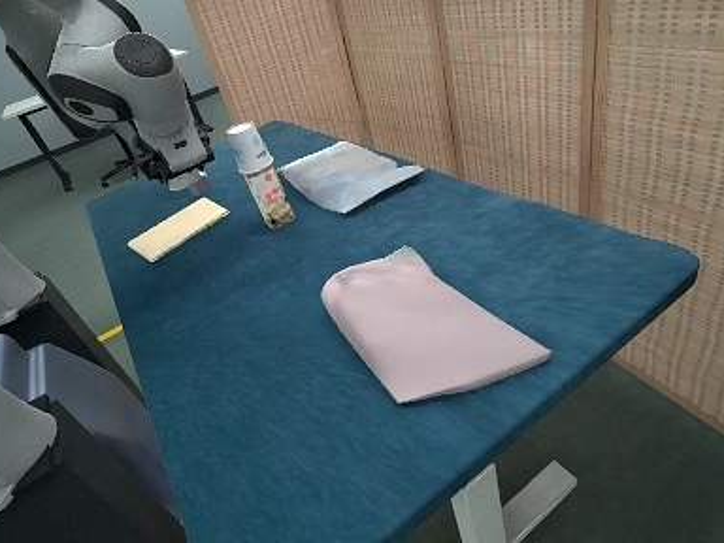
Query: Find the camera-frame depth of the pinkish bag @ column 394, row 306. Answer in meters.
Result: around 0.604 metres
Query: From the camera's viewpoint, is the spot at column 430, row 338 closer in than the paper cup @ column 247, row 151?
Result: yes
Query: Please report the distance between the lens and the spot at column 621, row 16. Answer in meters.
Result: around 0.861 metres
